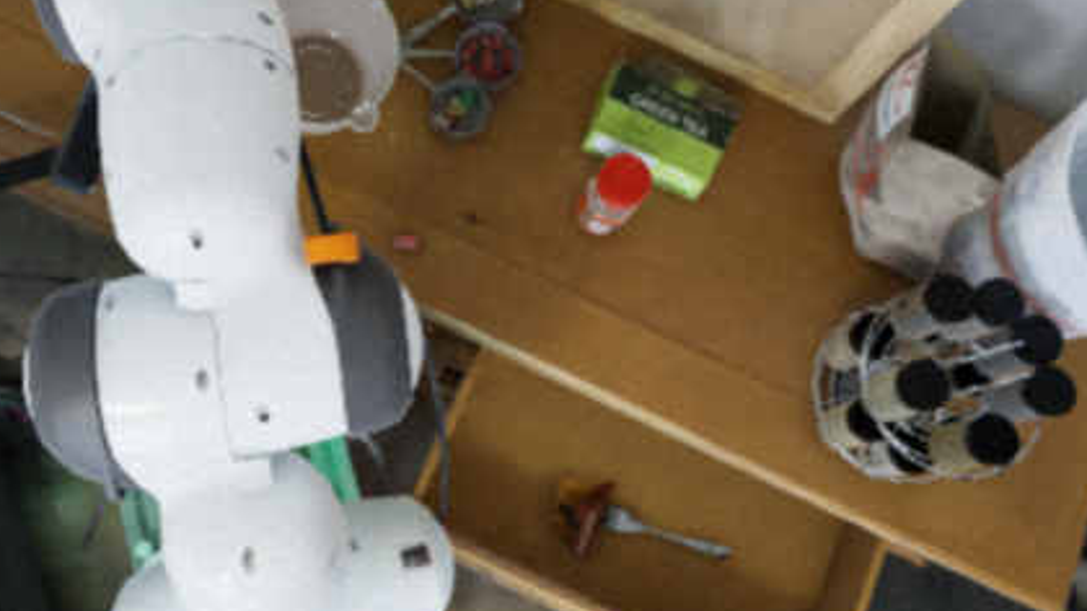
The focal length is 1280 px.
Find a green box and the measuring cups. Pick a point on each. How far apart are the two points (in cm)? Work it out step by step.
Green box: at (653, 120), depth ≈ 133.9 cm
Measuring cups: at (503, 6), depth ≈ 142.6 cm
Difference in the image plane ≈ 20.1 cm
Depth difference = 142.6 - 133.9 = 8.7 cm
Straight-line distance = √(difference in the image plane² + depth difference²) = √(20.1² + 8.7²) = 21.9 cm
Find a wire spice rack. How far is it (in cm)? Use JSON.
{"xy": [839, 394], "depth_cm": 133.2}
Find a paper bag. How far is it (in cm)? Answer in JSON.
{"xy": [945, 138], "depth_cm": 132.2}
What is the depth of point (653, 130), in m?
1.335
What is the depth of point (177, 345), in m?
0.669
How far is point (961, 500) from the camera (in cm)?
131.9
